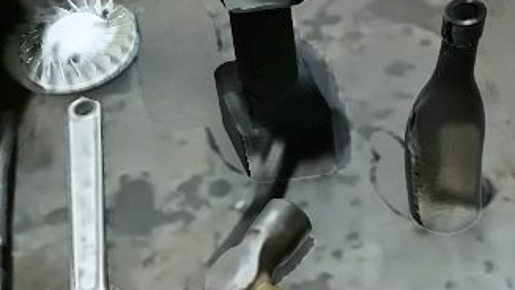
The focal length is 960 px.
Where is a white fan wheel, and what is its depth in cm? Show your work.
Pixel: (60, 66)
Endpoints: (23, 68), (130, 20)
Apparent size = sqrt((130 - 23)**2 + (68 - 20)**2) = 117 px
Actual size ~ 11.4 cm
Distance from the camera = focal length * actual size / apparent size = 960 * 11.4 / 117 = 93.5 cm
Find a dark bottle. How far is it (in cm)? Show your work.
Pixel: (438, 122)
Endpoints: (409, 115), (484, 116)
Apparent size = sqrt((484 - 409)**2 + (116 - 115)**2) = 75 px
Actual size ~ 4.9 cm
Distance from the camera = focal length * actual size / apparent size = 960 * 4.9 / 75 = 62.7 cm
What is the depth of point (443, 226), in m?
0.724
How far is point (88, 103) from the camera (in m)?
0.878
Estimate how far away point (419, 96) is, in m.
0.661
